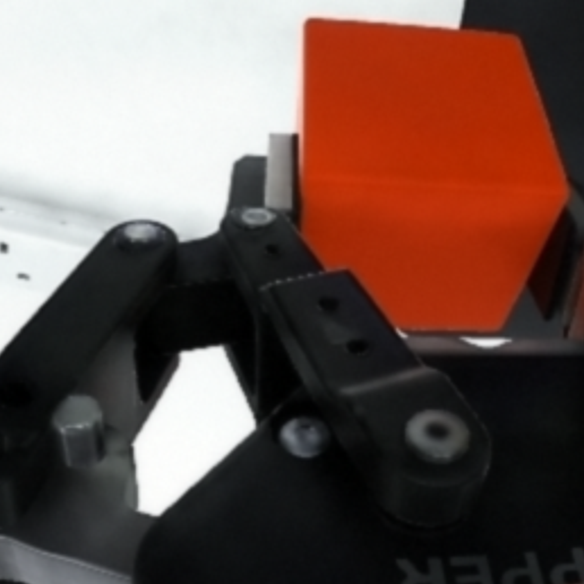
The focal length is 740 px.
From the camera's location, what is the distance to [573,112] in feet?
0.997

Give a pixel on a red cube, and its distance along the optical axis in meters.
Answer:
(399, 195), 0.128 meters

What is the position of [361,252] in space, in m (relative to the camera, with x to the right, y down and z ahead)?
(0.013, -0.008, 0.142)

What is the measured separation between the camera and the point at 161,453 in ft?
2.088

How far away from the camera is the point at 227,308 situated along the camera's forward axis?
4.64 inches

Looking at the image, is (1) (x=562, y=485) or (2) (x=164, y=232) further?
(2) (x=164, y=232)

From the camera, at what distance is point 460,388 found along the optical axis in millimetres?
90

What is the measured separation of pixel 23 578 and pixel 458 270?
0.101 metres

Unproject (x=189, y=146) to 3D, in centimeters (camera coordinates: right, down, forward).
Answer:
(-4.7, -6.7, 33.1)

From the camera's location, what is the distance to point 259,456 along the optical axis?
0.261 feet

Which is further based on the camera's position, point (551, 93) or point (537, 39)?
point (551, 93)

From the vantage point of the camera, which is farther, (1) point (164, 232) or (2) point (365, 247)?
(2) point (365, 247)

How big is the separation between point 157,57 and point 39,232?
0.118 meters

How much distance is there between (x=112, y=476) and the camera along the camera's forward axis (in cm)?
8.3

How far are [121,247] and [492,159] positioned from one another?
68mm

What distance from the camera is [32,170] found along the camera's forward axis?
0.346 metres

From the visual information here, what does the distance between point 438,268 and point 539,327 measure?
331 mm

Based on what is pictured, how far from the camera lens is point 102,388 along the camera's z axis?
9.4 centimetres
